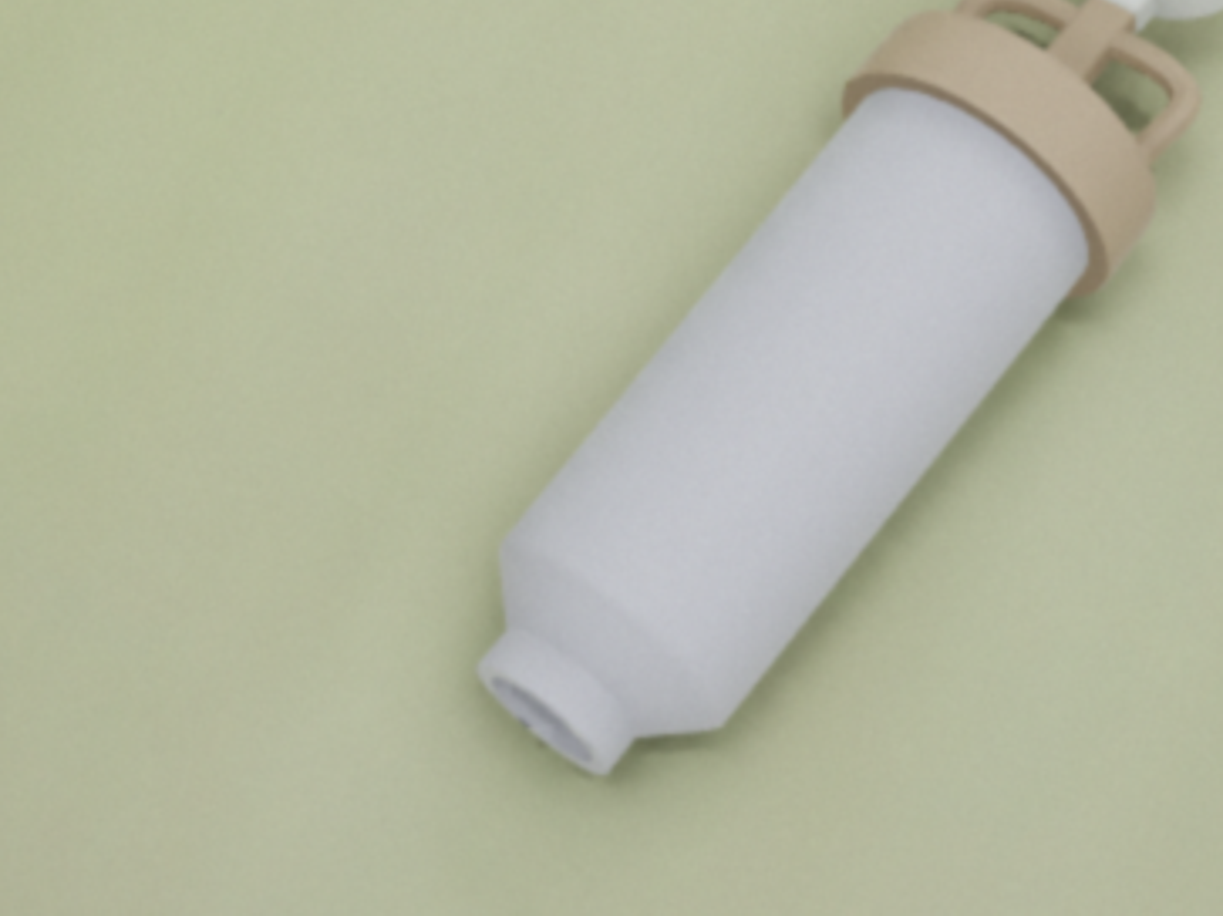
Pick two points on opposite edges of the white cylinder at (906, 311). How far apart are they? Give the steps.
Actual size ≈ 4.5 cm
Endpoints: (774, 212), (997, 379)
Size in pixels = √((997 - 774)² + (379 - 212)²) = 279 px
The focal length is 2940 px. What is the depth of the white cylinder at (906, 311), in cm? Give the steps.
Distance from the camera = focal length × actual size / size in pixels = 2940 × 4.5 / 279 = 47.4 cm
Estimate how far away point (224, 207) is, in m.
0.506
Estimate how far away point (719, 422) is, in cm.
45.1
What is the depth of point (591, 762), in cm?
45.5
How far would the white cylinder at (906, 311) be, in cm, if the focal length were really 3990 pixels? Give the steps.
Distance from the camera = focal length × actual size / size in pixels = 3990 × 4.5 / 279 = 64.4 cm
